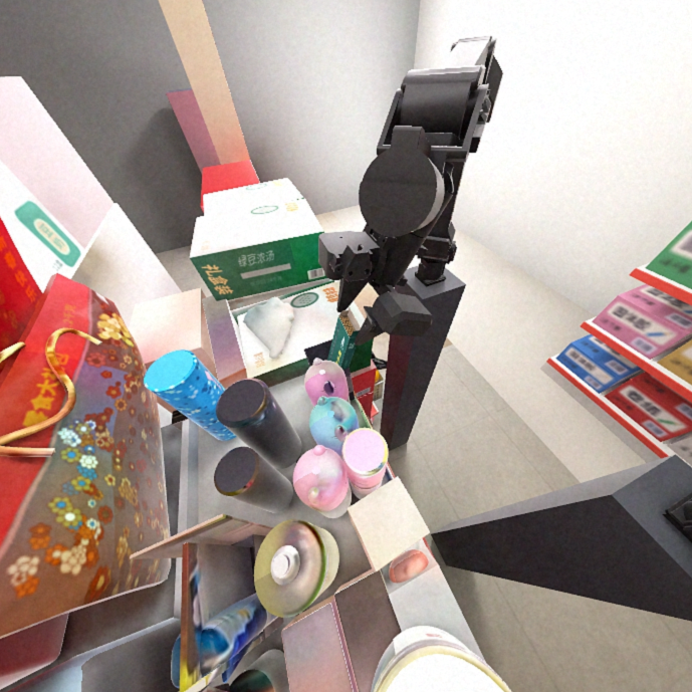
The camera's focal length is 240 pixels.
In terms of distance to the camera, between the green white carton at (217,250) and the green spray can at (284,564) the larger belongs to the green white carton.
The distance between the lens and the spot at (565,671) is 1106 mm.
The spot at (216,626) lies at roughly 199 mm from the camera.
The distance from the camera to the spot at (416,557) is 282 mm.
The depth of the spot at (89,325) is 330 mm.
